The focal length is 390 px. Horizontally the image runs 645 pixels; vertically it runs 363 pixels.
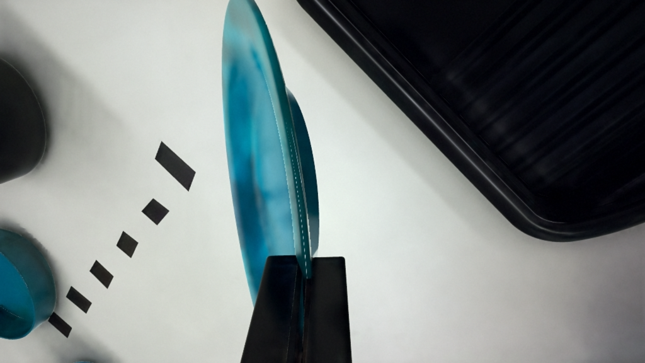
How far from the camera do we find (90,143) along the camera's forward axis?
32.7 cm

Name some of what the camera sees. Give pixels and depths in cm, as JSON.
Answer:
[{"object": "shiny teal disc", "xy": [251, 81], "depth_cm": 11.8}]

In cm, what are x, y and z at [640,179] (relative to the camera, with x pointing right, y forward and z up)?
(16.7, 20.8, 0.1)

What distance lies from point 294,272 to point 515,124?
210 millimetres

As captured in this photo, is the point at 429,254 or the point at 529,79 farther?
the point at 429,254

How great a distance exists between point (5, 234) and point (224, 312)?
229 mm

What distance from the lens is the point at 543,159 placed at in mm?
237

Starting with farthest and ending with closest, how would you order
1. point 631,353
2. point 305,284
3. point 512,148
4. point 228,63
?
point 631,353 → point 512,148 → point 228,63 → point 305,284

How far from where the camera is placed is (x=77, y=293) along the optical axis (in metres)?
0.391

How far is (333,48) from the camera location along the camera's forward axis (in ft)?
0.826

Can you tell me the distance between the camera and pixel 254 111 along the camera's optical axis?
0.125 m

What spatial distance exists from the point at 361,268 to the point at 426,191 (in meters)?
0.079

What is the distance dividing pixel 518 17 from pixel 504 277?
16.5 centimetres

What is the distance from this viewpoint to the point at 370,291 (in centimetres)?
30.2

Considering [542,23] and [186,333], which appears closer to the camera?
[542,23]

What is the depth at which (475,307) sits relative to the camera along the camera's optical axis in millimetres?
283

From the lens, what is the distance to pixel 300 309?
0.065m

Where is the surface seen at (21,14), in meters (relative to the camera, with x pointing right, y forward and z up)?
(-0.233, 0.305, 0.129)
